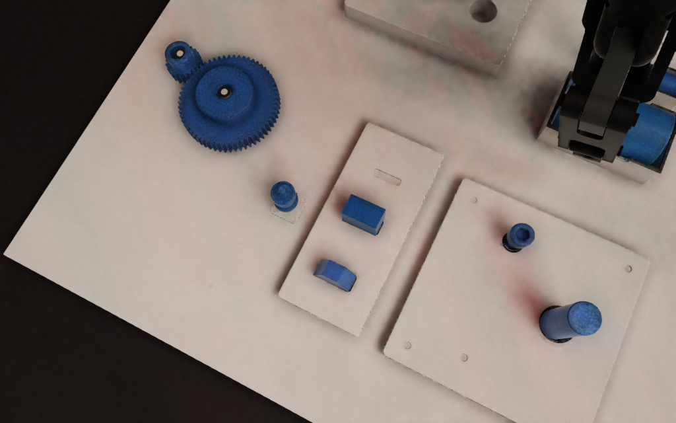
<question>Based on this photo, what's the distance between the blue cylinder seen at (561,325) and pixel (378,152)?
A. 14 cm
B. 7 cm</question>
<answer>A</answer>
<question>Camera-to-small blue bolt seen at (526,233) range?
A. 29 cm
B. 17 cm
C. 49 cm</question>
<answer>A</answer>
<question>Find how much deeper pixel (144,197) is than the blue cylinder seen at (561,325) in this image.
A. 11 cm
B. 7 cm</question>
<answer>B</answer>
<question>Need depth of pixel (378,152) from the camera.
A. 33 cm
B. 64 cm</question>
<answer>A</answer>
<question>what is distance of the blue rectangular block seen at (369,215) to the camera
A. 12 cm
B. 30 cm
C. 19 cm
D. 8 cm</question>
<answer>B</answer>
